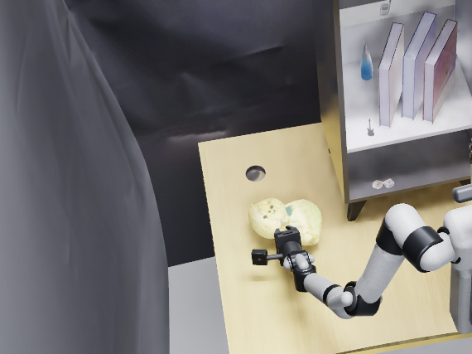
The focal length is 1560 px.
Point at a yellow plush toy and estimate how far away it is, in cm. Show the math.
Position in the image: (269, 211)
Endpoints: (249, 220), (321, 222)
Span in the image = sqrt((321 - 249)^2 + (222 - 220)^2) = 72 px
True span ≈ 20.1 cm
Distance from the camera = focal length * true span / span in the image = 1560 * 20.1 / 72 = 435.5 cm
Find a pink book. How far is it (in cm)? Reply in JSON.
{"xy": [436, 76], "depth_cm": 403.9}
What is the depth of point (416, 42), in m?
4.016
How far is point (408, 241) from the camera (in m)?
3.667
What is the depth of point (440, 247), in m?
3.646
